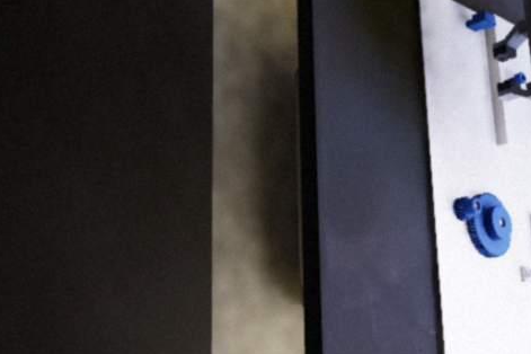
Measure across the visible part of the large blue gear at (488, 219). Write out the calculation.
Actual size ≈ 6.3 cm
Opposite edges: (488, 193), (488, 258)
Size in pixels = 258 − 193 = 65 px
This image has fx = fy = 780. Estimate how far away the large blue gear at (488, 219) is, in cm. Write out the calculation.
Depth = focal length × actual size ÷ size in pixels = 780 × 6.3 ÷ 65 = 75.6 cm
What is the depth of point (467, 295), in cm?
71.3
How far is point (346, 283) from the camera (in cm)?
61.6
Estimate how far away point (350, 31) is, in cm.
70.6
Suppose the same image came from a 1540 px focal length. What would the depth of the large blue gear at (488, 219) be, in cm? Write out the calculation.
Depth = focal length × actual size ÷ size in pixels = 1540 × 6.3 ÷ 65 = 149.3 cm
